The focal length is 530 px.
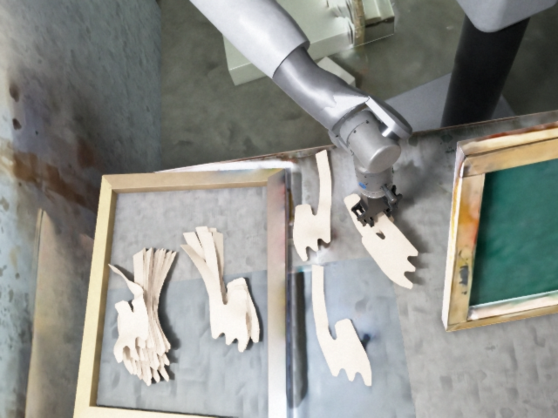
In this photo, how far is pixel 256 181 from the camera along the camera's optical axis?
109.7 centimetres

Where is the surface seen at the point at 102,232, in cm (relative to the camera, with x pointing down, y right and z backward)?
(4.8, -36.8, -111.5)

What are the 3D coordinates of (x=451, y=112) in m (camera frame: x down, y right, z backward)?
(-0.254, 0.455, -1.410)

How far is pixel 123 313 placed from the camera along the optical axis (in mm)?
1035

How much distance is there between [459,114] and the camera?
4.536 ft

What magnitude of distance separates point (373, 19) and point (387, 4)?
8.9 centimetres

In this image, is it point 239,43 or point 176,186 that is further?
point 176,186

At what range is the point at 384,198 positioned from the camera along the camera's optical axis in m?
0.910

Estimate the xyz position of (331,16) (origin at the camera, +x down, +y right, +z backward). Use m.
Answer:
(-0.787, 0.215, -2.177)

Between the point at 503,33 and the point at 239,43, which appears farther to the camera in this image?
the point at 503,33

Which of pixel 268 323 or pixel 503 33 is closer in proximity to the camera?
pixel 268 323

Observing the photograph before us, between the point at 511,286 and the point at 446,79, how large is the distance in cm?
107.4

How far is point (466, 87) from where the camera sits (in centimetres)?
127.4

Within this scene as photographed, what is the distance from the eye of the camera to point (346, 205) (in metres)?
1.072

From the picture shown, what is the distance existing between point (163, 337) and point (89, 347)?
0.155 meters

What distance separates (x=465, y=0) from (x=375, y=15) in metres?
1.177

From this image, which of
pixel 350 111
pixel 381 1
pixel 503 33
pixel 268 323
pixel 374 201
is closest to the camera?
pixel 350 111

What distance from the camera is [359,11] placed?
7.028 ft

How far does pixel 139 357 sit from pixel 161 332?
62 mm

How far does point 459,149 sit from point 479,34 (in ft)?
1.766

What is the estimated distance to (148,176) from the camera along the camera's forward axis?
3.758ft

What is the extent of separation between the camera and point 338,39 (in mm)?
2168

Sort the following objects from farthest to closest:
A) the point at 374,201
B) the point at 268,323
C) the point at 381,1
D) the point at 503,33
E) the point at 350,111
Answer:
the point at 381,1 > the point at 503,33 > the point at 268,323 > the point at 374,201 > the point at 350,111
